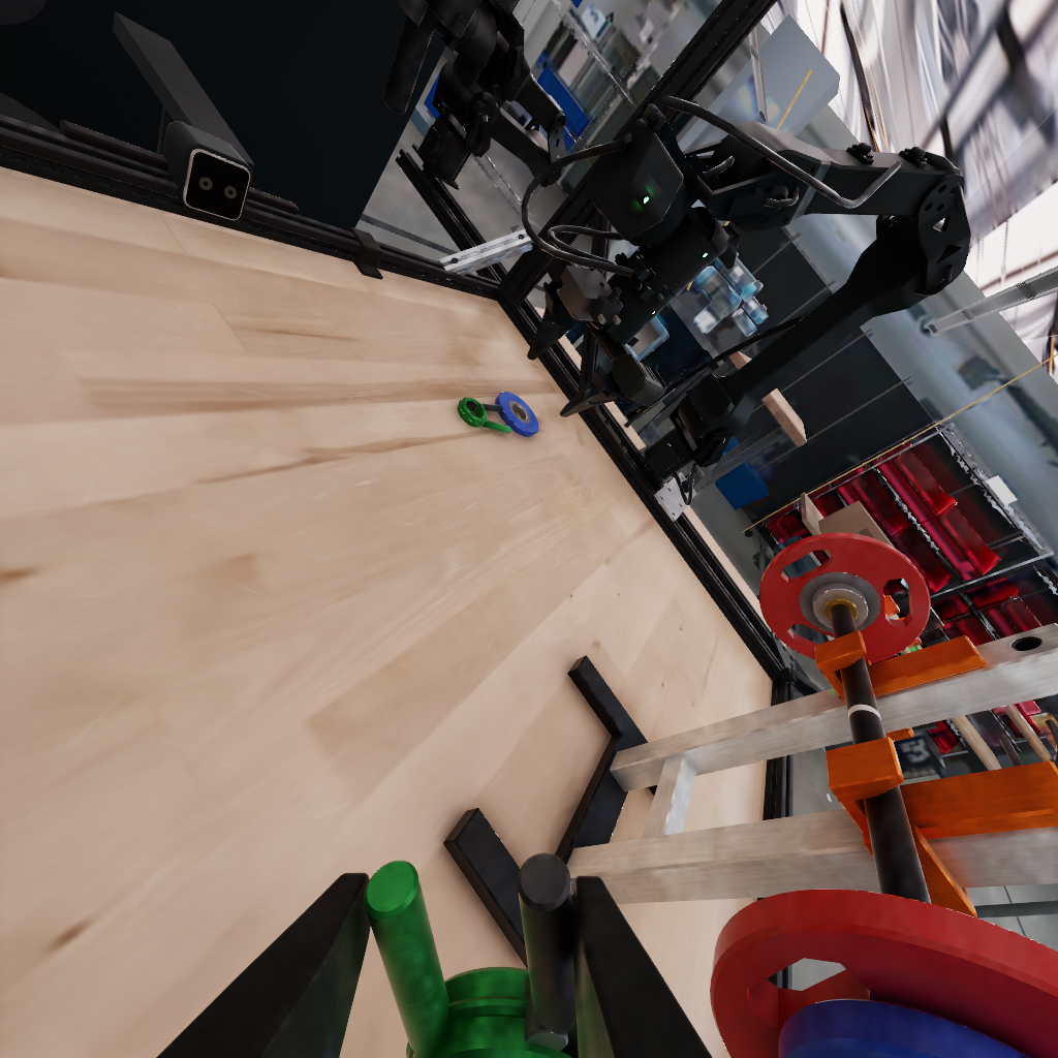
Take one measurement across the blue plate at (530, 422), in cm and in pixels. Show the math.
True size ≈ 6.3 cm
Opposite edges: (498, 395), (536, 433)
Size in the image = √((536 − 498)² + (433 − 395)²) = 54 px
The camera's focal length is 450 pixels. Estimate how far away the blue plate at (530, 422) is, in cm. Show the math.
Distance = focal length × true size ÷ size in the image = 450 × 6.3 ÷ 54 = 52.5 cm
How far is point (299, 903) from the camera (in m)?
0.186
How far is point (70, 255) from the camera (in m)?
0.266
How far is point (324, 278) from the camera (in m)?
0.428
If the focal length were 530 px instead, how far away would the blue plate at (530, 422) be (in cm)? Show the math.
Distance = focal length × true size ÷ size in the image = 530 × 6.3 ÷ 54 = 61.8 cm
